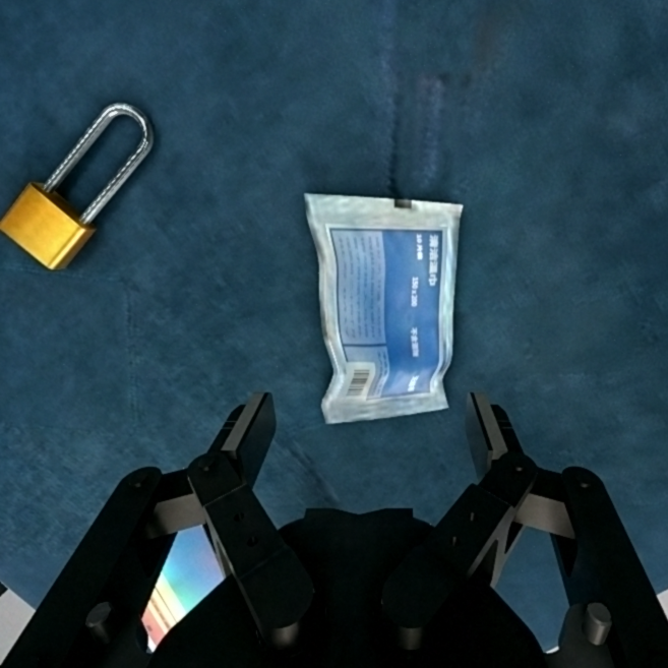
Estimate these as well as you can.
Work out how far the gripper fingertips are from point (x=107, y=387). (in centimeters) Round it. Return JSON.
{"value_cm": 19}
In the direction the gripper is pointing, how far off is the yellow padlock located at (x=63, y=223) (centimeters)? Round it. Return JSON.
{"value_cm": 7}
How much must you move, and which ways, to put your fingers on point (x=249, y=303) (centimeters)? Round it. Return JSON. Use signs: + is right and down and forward.
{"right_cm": -8, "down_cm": -2, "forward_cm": 7}
Compute the x-y correction (gripper frame, no approach) needed to point the gripper at the yellow padlock located at (x=63, y=223). (in centimeters) Round it. Return JSON. Count right and down as positive.
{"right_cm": -17, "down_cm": -7}
gripper pushed 3.5 cm where it points... still short of point (x=0, y=366)? Return JSON.
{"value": true}
To center the gripper on point (x=0, y=366), go left or right? Return JSON.
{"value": "left"}
